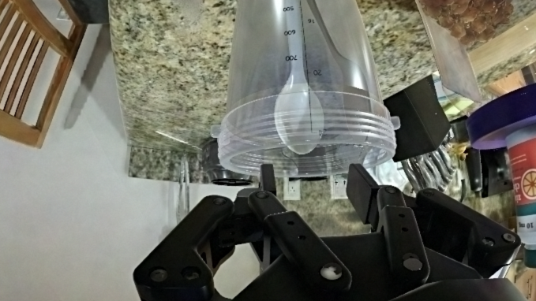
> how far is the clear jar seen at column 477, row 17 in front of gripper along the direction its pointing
0.009 m forward.
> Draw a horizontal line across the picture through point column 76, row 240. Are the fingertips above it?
Yes.
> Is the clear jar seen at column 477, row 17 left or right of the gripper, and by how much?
That's 0.128 m right.
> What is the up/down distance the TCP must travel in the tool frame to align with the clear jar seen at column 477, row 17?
0.110 m up relative to the gripper axis.
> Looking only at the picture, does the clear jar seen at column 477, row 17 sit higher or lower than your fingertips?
The clear jar seen at column 477, row 17 is higher in the picture.
